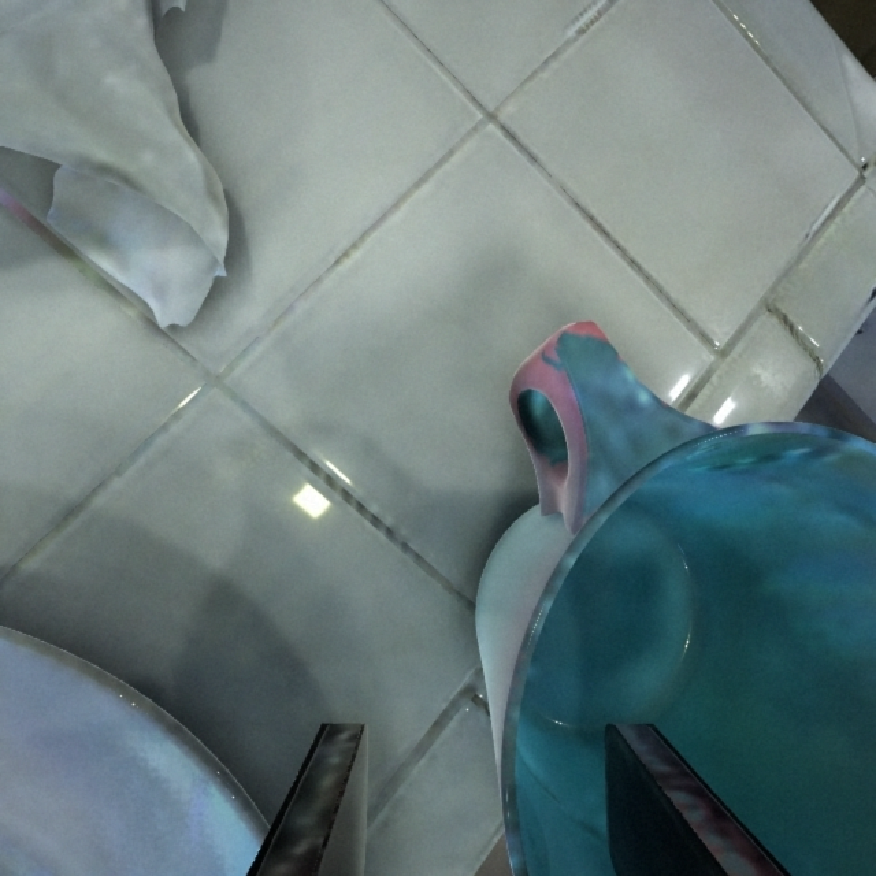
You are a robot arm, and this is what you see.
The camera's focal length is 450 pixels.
(1) Which direction along the image's vertical axis must the gripper shift to point at the surface at 181,789?
Solution: Down
(2) How far would the fingers have to move in a straight line to touch the surface at 845,316?
Solution: Approximately 18.5cm
(3) Need the left-right offset of the surface at 564,91 wrt the fingertips.
Solution: 3.1cm right
(4) What's the horizontal offset of the surface at 181,789 from the tool tip in this view?
Solution: 5.9cm left
(5) i need the depth for the surface at 564,91
Solution: Approximately 14.1cm
